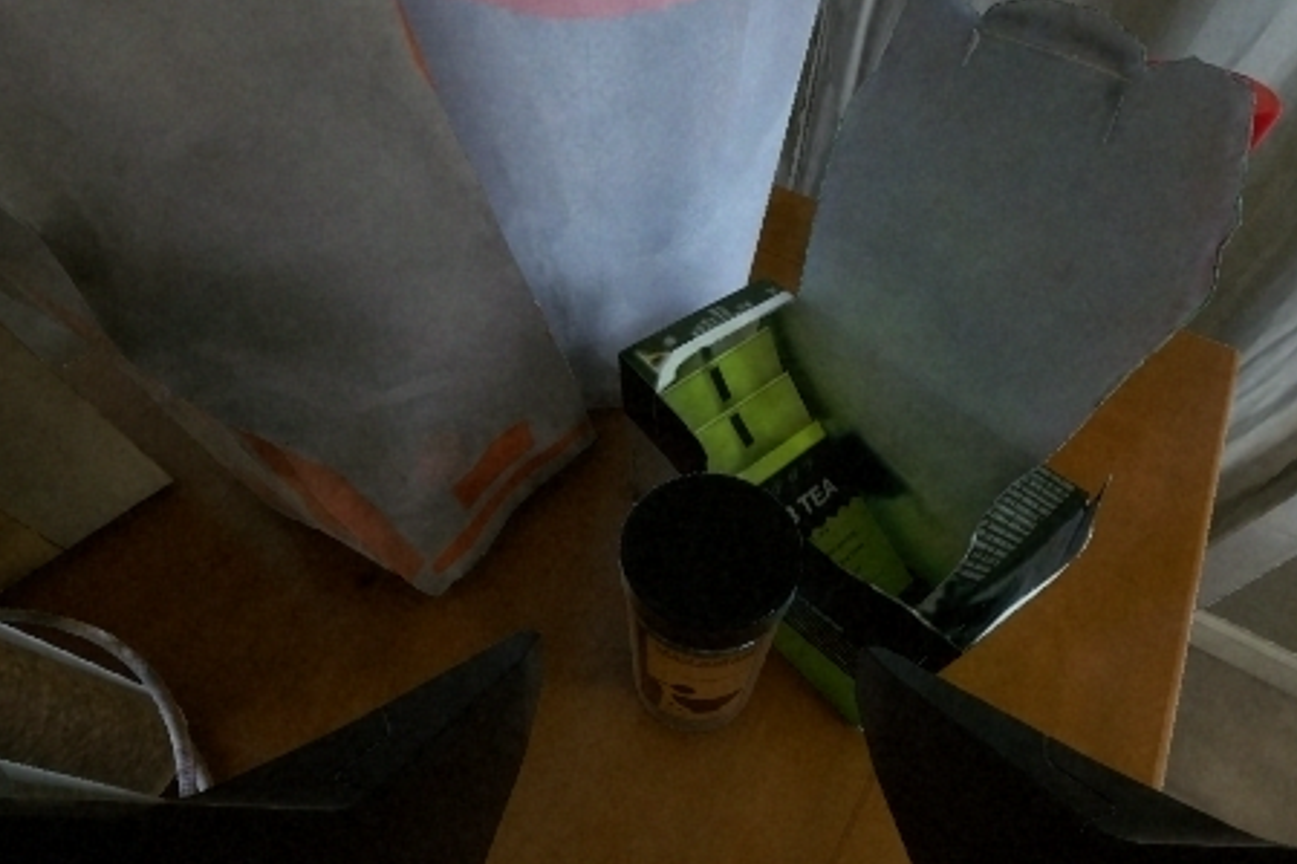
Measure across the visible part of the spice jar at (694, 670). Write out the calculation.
Actual span ≈ 3.6 cm
Edges: (633, 663), (756, 679)
Span in the image = √((756 − 633)² + (679 − 663)²) = 124 px
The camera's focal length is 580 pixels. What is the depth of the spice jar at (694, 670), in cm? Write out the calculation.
Distance from the camera = focal length × actual span / span in the image = 580 × 3.6 / 124 = 16.8 cm
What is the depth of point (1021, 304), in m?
0.147
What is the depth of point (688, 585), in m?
0.134
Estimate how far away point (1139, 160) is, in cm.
11.4
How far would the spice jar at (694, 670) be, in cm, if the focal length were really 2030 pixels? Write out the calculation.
Distance from the camera = focal length × actual span / span in the image = 2030 × 3.6 / 124 = 58.9 cm
